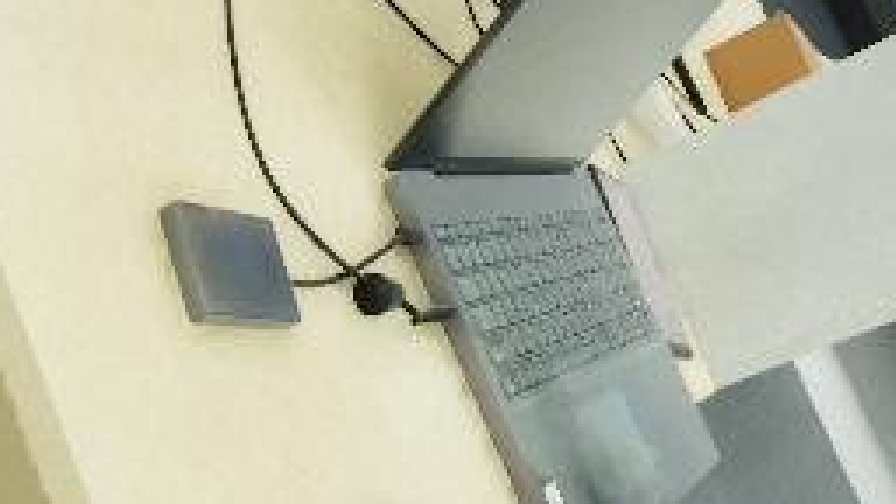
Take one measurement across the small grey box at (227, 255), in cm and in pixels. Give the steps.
Real span ≈ 5.2 cm
Edge pixels: (213, 207), (248, 328)
Span in pixels = √((248 - 213)² + (328 - 207)²) = 126 px
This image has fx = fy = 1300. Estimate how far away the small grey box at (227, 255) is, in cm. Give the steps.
Depth = focal length × real span / span in pixels = 1300 × 5.2 / 126 = 53.7 cm
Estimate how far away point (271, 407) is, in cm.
52.7
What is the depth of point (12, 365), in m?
0.431
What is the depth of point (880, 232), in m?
1.031
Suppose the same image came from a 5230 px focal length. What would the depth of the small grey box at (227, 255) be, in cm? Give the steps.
Depth = focal length × real span / span in pixels = 5230 × 5.2 / 126 = 215.8 cm
